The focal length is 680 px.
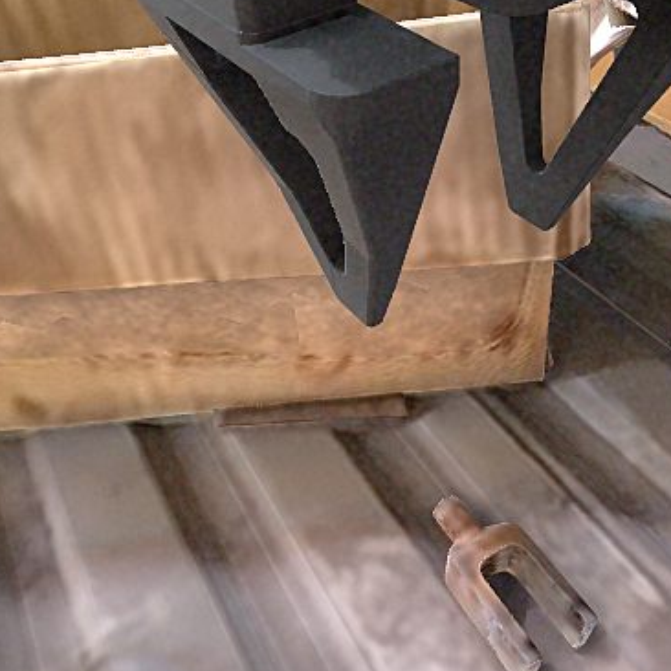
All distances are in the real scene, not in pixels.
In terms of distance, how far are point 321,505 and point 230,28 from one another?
23.7 cm

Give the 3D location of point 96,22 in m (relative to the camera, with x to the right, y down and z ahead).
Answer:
(-0.138, -0.182, 0.402)

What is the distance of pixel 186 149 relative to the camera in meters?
0.235

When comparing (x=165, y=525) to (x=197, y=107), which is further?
(x=165, y=525)

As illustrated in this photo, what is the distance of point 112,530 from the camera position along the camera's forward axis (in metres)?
0.303

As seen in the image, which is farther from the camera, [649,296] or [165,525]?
[649,296]

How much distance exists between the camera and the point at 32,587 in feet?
0.975

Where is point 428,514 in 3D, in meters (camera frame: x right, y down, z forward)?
(0.042, 0.080, 0.300)

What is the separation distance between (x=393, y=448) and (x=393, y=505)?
36mm

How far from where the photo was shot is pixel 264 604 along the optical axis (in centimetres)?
28.0

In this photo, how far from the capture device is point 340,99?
8.3 centimetres

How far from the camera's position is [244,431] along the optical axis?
33.4 cm

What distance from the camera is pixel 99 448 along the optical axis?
1.103ft

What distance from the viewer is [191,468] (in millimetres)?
332

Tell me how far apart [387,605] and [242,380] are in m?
0.125

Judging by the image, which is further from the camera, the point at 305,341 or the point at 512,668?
the point at 305,341

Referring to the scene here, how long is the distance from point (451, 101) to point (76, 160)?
18.1 centimetres
